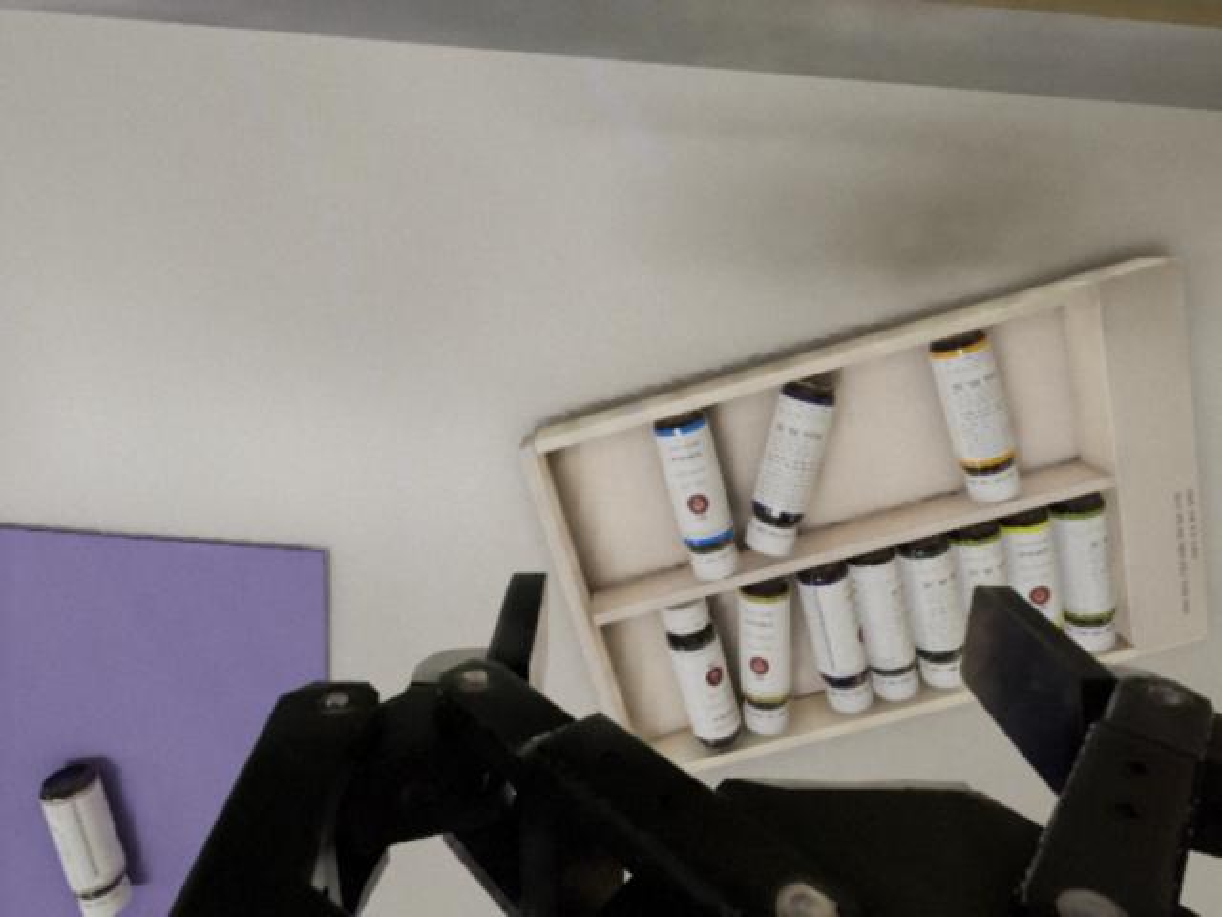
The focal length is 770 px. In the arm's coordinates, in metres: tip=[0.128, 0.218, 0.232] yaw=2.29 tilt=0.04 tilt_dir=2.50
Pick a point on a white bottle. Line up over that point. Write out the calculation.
White bottle: at (789, 425)
Going straight down, the gripper lands at: (664, 422)
Gap right in the image ≈ 0.055 m
Gap up in the image ≈ 0.000 m
Image right, in the arm's axes = (cos(yaw), sin(yaw)) = (cos(2.29), sin(2.29)) = (-0.659, 0.752)
Image up, in the arm's axes = (-sin(yaw), cos(yaw)) = (-0.752, -0.659)
Move = gap right × image right + gap up × image up = 0.055 × (-0.659, 0.752) + 0.000 × (-0.752, -0.659) = (-0.036, 0.041) m
New position = tip + move = (0.128, 0.218) + (-0.036, 0.041) = (0.092, 0.259) m
Distance to move = √((-0.036)² + 0.041²) = 0.055 m
Lined up to begin with (within 0.02 m)? 0.055 ≥ 0.02, so no
